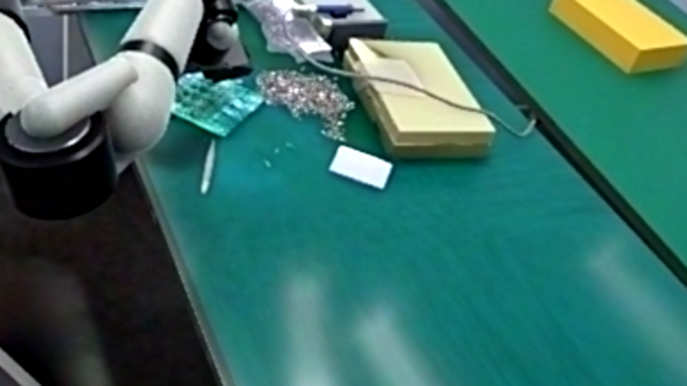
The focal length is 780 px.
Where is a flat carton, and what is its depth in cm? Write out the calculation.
Position in the image: (448, 124)
Opposite edges: (379, 110), (492, 140)
Apparent span = √((492 - 379)² + (140 - 110)²) = 117 px
Physical span ≈ 20.9 cm
Distance = focal length · physical span / apparent span = 780 · 20.9 / 117 = 139.3 cm
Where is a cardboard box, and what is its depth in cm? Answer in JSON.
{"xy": [370, 107], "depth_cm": 142.4}
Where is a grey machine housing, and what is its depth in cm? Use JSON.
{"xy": [330, 15], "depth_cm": 157.1}
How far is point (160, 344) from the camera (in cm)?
185.5
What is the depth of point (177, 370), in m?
1.811
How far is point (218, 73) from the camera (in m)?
1.007
